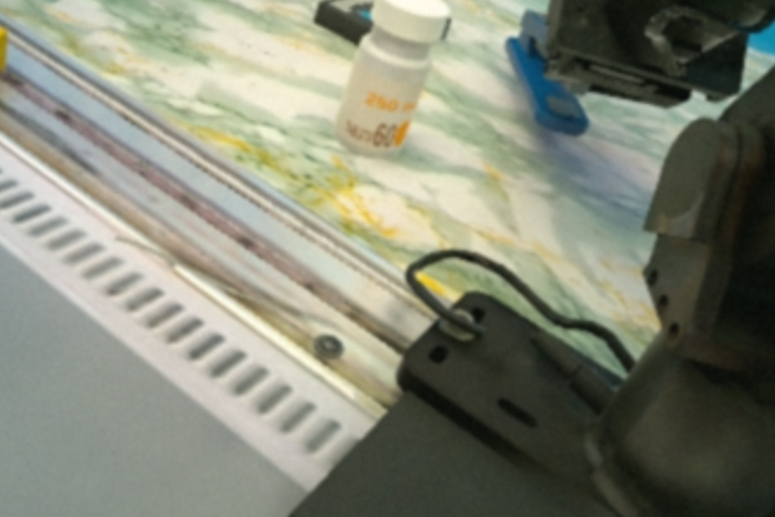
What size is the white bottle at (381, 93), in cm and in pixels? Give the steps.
True size ≈ 6.9 cm
Endpoints: (361, 155), (400, 38)
Size in pixels = √((400 - 361)² + (155 - 38)²) = 123 px
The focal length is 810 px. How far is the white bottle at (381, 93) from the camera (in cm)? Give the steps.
Depth = focal length · true size / size in pixels = 810 · 6.9 / 123 = 45.4 cm
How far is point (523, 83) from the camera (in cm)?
54.0
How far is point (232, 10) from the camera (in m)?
0.579
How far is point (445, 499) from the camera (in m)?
0.259
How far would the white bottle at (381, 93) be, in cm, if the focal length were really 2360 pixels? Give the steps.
Depth = focal length · true size / size in pixels = 2360 · 6.9 / 123 = 132.4 cm
